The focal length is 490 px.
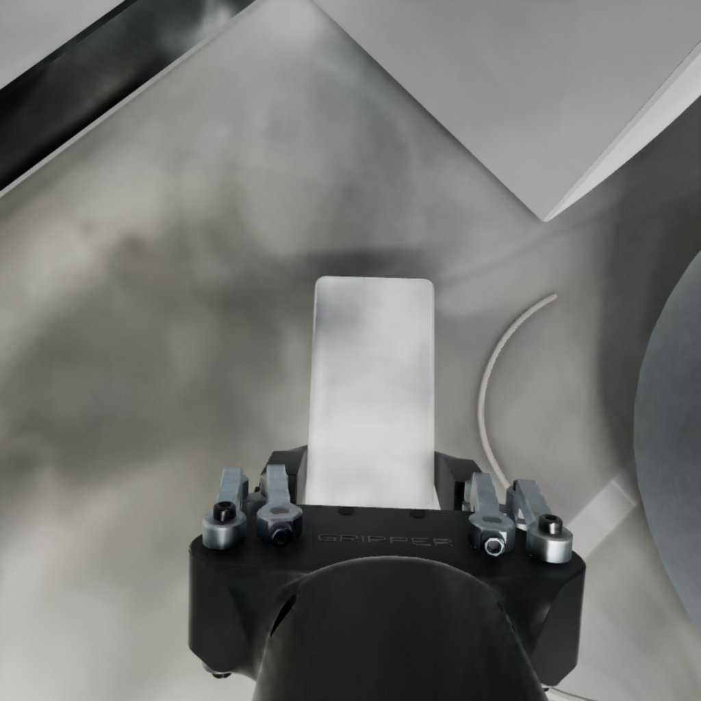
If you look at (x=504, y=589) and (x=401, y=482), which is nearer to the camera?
(x=504, y=589)

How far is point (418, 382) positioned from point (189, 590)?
131 millimetres

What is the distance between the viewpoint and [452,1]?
0.32 m

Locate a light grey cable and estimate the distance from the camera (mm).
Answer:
(513, 328), 400 mm

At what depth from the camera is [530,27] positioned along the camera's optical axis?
0.29m

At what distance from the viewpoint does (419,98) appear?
423 mm

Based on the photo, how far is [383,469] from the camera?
211 mm

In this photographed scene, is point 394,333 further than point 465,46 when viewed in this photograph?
No

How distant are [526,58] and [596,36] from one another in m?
0.05

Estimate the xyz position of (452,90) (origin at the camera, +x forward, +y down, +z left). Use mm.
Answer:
(382, -203, -80)

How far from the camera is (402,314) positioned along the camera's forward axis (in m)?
0.22

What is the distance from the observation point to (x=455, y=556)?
4.49 inches

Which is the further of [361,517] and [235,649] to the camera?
[361,517]

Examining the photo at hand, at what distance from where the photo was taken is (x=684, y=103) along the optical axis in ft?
1.14

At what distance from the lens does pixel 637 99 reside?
0.877ft

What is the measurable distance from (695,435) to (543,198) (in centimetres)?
21.1

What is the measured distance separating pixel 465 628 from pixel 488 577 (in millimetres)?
37

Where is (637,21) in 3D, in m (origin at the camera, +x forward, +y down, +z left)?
(0.239, -0.160, -0.140)
